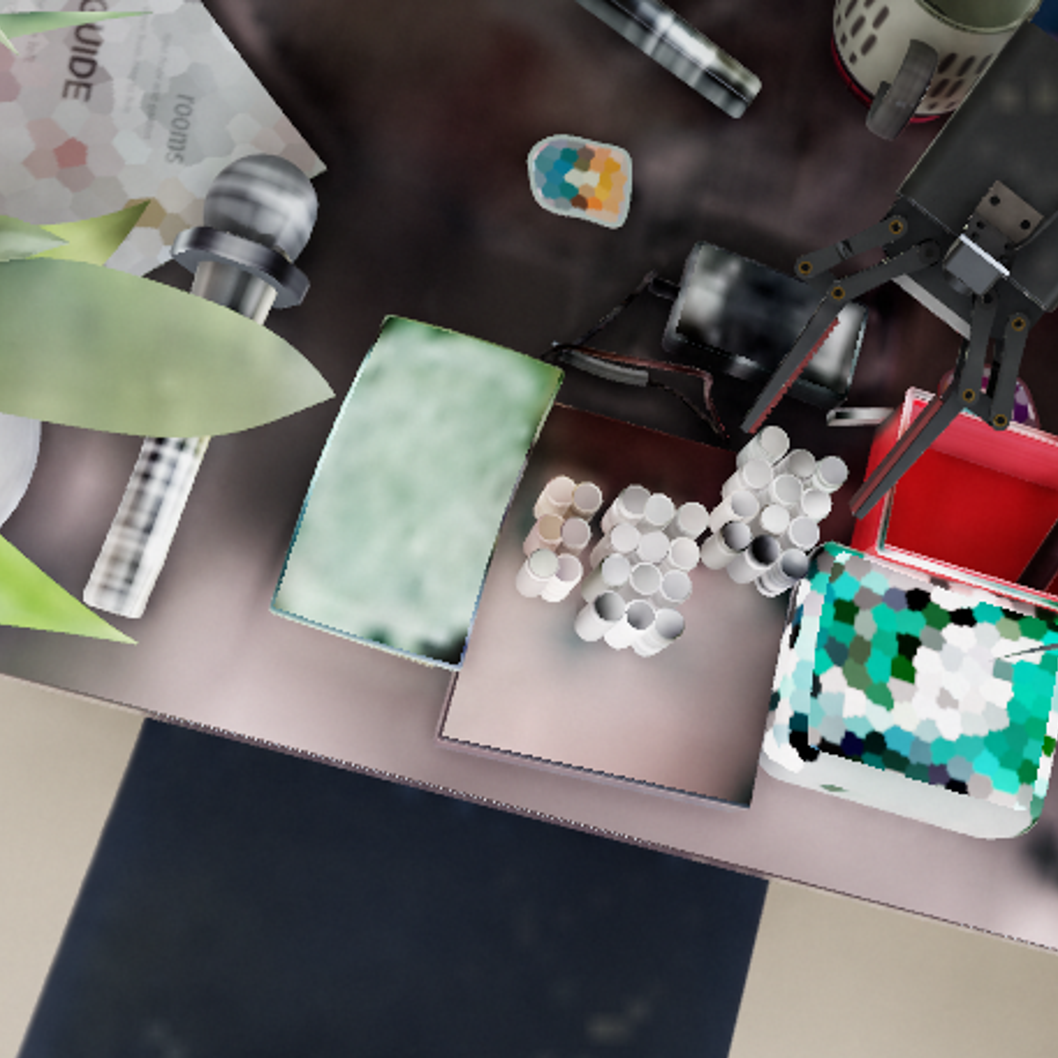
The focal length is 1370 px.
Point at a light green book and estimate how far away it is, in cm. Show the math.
Position in the image: (427, 512)
Endpoints: (362, 643), (470, 335)
Size in the image = √((470 - 362)² + (643 - 335)²) = 326 px
True size ≈ 16.0 cm
Distance = focal length × true size / size in the image = 1370 × 16.0 / 326 = 67.2 cm
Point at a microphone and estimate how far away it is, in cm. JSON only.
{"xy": [269, 228], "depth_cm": 65.2}
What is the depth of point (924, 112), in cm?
81.4
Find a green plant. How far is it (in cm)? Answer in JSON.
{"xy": [86, 376], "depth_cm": 36.4}
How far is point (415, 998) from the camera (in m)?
0.88
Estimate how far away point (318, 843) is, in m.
0.88
